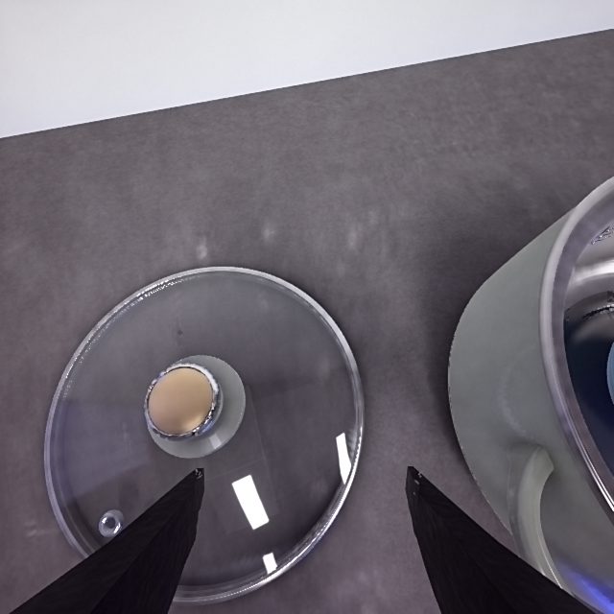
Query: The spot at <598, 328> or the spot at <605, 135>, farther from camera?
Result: The spot at <605, 135>.
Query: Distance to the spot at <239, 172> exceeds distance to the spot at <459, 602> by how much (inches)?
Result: 10.1 in.
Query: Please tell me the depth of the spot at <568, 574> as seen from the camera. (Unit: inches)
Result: 6.3 in.
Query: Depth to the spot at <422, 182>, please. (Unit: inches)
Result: 13.0 in.
